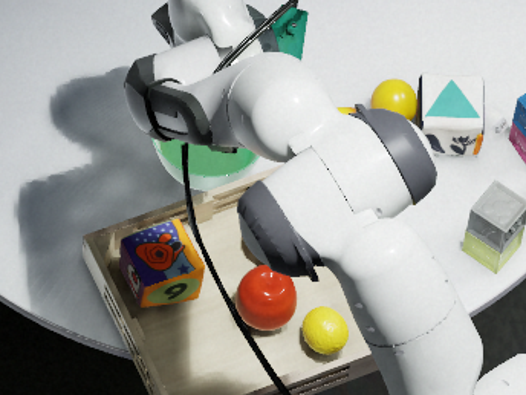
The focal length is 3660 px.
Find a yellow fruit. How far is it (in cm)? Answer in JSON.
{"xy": [320, 337], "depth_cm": 442.6}
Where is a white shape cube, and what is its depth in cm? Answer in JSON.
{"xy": [456, 112], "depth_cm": 454.5}
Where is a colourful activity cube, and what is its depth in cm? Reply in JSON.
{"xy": [165, 270], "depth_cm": 441.8}
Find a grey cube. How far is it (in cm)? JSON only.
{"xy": [509, 216], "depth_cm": 445.7}
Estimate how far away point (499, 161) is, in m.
4.613
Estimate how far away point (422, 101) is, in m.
4.553
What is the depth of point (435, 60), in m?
4.675
